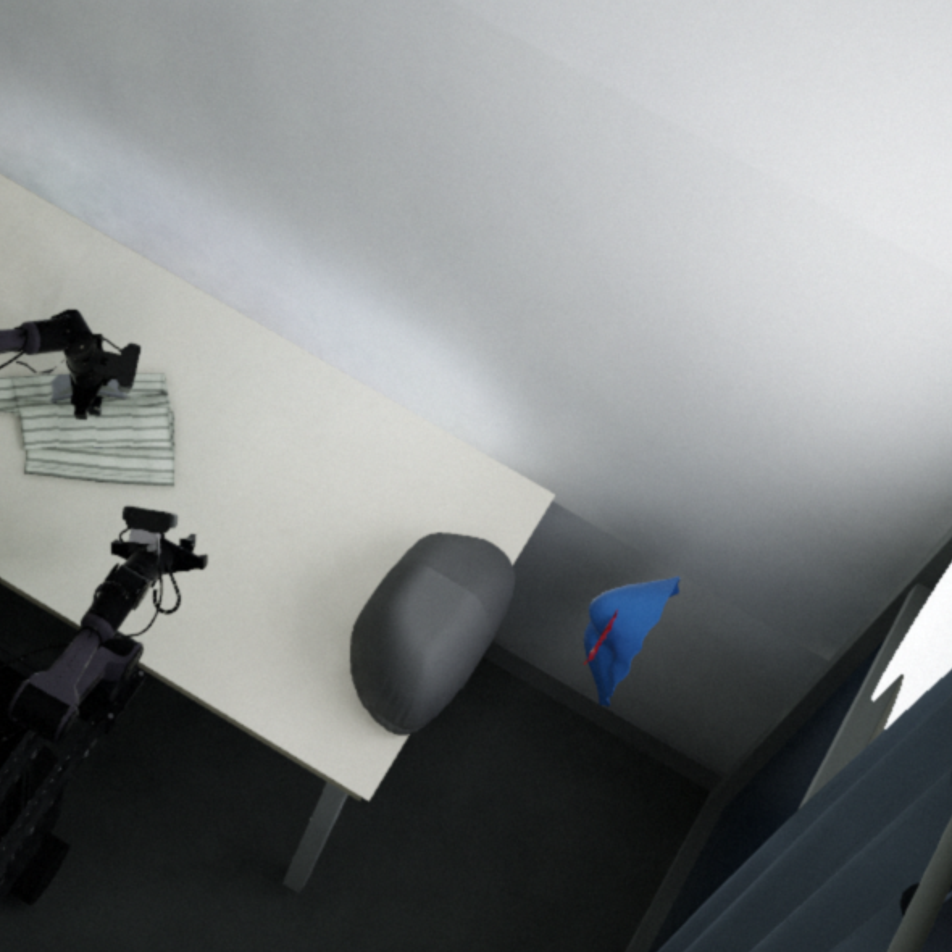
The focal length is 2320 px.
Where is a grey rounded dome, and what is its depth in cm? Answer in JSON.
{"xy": [418, 612], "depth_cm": 381.7}
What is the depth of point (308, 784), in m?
4.752
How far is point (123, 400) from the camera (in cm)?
421.9
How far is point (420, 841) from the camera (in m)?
4.726
